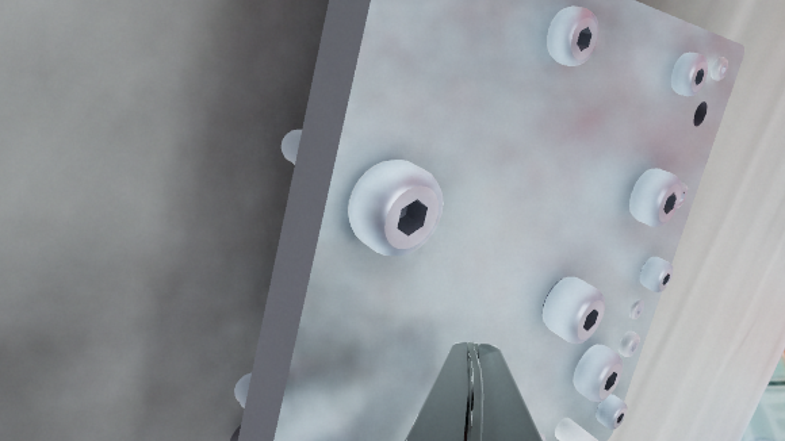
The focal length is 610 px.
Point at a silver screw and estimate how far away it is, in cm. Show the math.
Location: (569, 298)
Opposite edges: (558, 335), (587, 284)
Apparent span = sqrt((587 - 558)^2 + (335 - 284)^2) = 59 px
Physical span ≈ 1.2 cm
Depth = focal length * physical span / apparent span = 610 * 1.2 / 59 = 12.4 cm
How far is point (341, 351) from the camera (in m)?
0.09
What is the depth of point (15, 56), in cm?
8.3
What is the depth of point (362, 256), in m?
0.09
